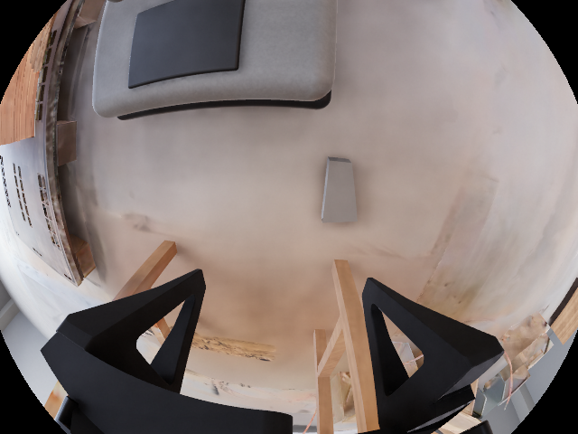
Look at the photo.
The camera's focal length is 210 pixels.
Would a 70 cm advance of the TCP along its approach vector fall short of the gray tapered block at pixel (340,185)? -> nope
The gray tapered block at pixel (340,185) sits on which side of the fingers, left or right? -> right
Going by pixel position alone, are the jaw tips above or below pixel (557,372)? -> In the photo, the jaw tips are above pixel (557,372).
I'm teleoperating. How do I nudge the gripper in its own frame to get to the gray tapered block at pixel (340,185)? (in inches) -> Go 4.4 in right, 1.9 in down and 14.6 in forward.
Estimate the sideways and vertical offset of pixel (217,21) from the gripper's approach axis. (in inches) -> Aligning the claw with pixel (217,21) in the gripper frame takes 4.1 in left and 9.8 in up.
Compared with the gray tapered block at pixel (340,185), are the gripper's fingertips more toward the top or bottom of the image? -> The gripper's fingertips are closer to the bottom edge than the gray tapered block at pixel (340,185).
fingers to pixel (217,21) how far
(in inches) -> Roughly 13.4 in.
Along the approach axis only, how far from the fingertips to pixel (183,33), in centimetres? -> I'd say 20.9 cm.
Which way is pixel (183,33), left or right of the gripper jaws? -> I'd say left.
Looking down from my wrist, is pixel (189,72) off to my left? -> yep
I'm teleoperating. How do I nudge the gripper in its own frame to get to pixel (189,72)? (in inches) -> The TCP reaches pixel (189,72) after a tool-frame translation of 5.7 in left, 6.7 in up and 8.3 in forward.
